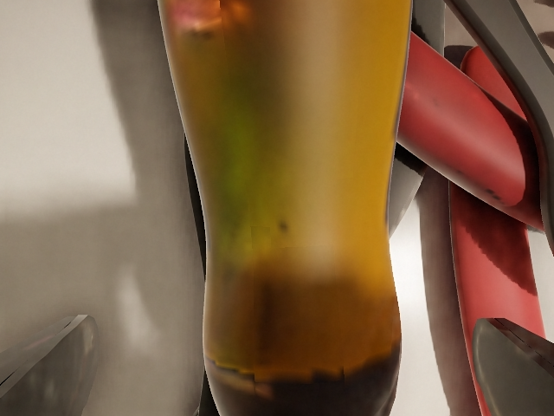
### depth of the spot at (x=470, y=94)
7.8 cm

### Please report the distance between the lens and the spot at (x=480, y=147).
7.8 cm

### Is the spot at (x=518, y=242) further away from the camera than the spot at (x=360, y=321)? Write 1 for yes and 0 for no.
1

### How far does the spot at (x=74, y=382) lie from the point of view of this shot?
6.2 cm

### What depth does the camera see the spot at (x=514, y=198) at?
8.0 cm

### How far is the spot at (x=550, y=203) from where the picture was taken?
7.5 cm

